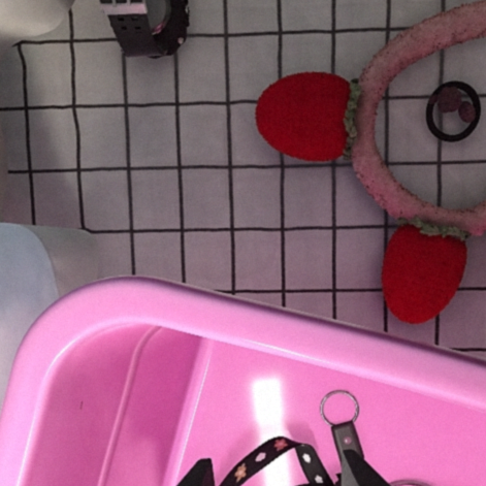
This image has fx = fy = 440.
<question>What's the end-effector-frame vertical offset between the gripper's line and the hair tie at pixel column 446, row 100?</question>
<answer>up by 97mm</answer>
<question>Depth of the pink headband at pixel column 421, row 272 from the viewer?</question>
<answer>293mm</answer>
<question>Could you tell me the side and height adjustment to line the gripper up with the black wristwatch at pixel column 129, row 4?</question>
<answer>left by 81mm; up by 149mm</answer>
